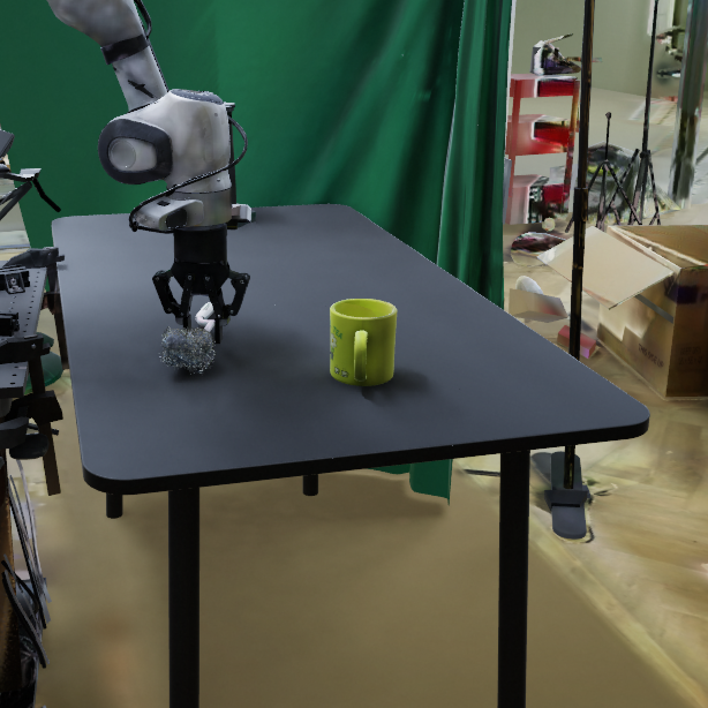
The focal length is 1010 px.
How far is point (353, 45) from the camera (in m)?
2.27
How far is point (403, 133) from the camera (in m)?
2.30
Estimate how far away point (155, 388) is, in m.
1.30
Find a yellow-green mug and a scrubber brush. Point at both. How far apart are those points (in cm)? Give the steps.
Yellow-green mug: pixel (360, 322), depth ≈ 128.4 cm
Scrubber brush: pixel (175, 345), depth ≈ 131.7 cm
Gap in the image plane ≈ 24.1 cm
Depth gap = 131.7 − 128.4 = 3.3 cm
Total distance = √(gap in the image plane² + depth gap²) = √(24.1² + 3.3²) = 24.3 cm
